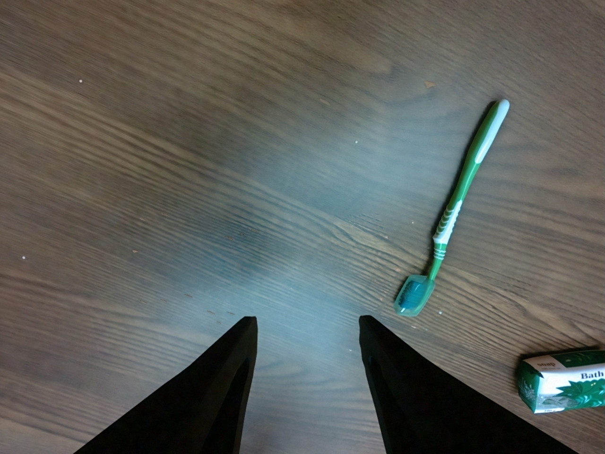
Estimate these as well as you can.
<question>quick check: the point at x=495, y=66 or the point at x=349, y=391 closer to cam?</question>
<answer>the point at x=495, y=66</answer>
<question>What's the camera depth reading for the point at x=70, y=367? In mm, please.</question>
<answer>241 millimeters</answer>
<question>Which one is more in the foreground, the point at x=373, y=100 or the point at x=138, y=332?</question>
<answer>the point at x=373, y=100</answer>
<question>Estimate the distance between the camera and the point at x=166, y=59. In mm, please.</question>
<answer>169 millimeters</answer>
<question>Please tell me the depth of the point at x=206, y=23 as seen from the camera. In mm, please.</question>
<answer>163 millimeters</answer>
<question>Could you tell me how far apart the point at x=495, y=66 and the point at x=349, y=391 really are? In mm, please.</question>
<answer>326 millimeters</answer>
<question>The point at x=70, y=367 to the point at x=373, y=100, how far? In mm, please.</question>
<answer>383 millimeters</answer>
